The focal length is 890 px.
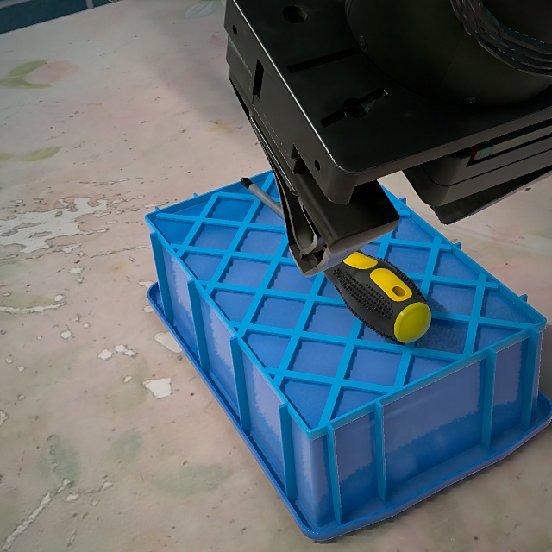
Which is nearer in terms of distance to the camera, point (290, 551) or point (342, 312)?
point (290, 551)

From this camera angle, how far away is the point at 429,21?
19.0 cm

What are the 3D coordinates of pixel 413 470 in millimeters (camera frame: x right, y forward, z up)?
(61, 392, -86)

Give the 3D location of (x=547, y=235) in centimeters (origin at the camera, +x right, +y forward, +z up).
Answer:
(16.0, 52.4, 2.4)

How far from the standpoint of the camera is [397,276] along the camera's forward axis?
1.225 ft

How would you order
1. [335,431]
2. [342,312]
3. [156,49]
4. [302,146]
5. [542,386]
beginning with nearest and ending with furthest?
[302,146]
[335,431]
[342,312]
[542,386]
[156,49]

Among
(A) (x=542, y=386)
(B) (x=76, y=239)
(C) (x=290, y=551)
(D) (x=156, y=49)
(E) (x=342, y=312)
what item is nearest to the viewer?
(C) (x=290, y=551)

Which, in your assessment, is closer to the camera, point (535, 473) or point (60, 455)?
point (535, 473)

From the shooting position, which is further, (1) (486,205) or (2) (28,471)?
(2) (28,471)

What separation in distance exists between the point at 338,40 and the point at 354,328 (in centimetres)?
19.2

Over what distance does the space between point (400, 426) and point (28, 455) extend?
0.596 feet

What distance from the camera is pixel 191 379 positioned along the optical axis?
18.03 inches

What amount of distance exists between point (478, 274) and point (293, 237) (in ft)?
0.480

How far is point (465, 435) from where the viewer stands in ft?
1.303

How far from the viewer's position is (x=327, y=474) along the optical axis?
0.362 metres

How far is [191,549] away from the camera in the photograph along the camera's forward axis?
1.242 ft

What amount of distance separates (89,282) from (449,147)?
1.176 feet

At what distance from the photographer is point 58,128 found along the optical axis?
68.0 centimetres

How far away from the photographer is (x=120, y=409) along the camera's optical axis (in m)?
0.446

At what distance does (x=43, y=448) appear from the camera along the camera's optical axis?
16.94 inches

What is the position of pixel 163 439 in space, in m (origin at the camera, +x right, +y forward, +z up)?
(-0.054, 0.428, -0.079)

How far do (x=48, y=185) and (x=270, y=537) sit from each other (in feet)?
1.095

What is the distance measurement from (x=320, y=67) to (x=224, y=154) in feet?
1.388
